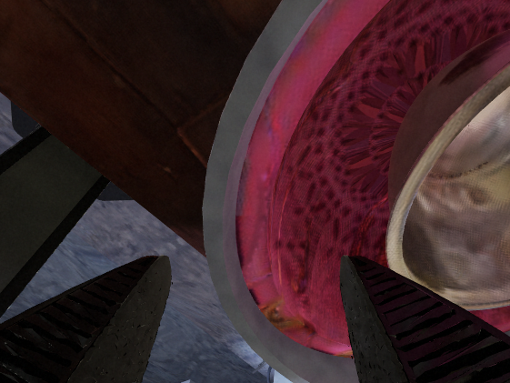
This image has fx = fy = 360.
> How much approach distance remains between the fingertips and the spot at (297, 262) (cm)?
Around 9.1 cm.
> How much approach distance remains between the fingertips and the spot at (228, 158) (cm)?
Around 3.6 cm.
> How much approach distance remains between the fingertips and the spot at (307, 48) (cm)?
Around 3.6 cm.
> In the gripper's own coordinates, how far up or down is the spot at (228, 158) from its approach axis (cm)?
1.7 cm up.
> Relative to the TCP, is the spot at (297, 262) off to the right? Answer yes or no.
Yes.
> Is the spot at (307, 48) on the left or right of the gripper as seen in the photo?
Right.
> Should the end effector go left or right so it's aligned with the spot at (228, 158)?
Left.
